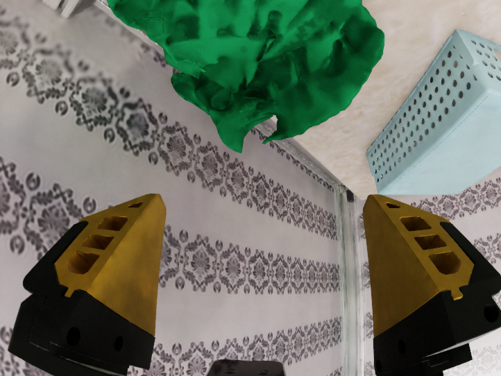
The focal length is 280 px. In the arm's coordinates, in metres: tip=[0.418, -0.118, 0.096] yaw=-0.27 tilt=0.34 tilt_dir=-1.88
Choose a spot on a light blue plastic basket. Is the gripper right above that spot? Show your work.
Light blue plastic basket: at (483, 116)
Going straight down, the gripper lands at: (267, 2)
Offset right in the picture ≈ 0.235 m
Offset up in the picture ≈ -0.071 m
Picture right, in the arm's axes = (cos(yaw), sin(yaw)) = (cos(-0.27), sin(-0.27)) = (0.964, -0.267)
Picture up, in the arm's axes = (-sin(yaw), cos(yaw)) = (0.267, 0.964)
Move = offset right × picture right + offset up × picture up = 0.235 × (0.964, -0.267) + (-0.071) × (0.267, 0.964) = (0.208, -0.131) m
Goal = tip + move = (0.418, -0.118) + (0.208, -0.131) = (0.626, -0.249) m
Length of the move = √(0.208² + (-0.131)²) = 0.246 m
Lined up (within 0.02 m)? 0.246 ≥ 0.02, so no
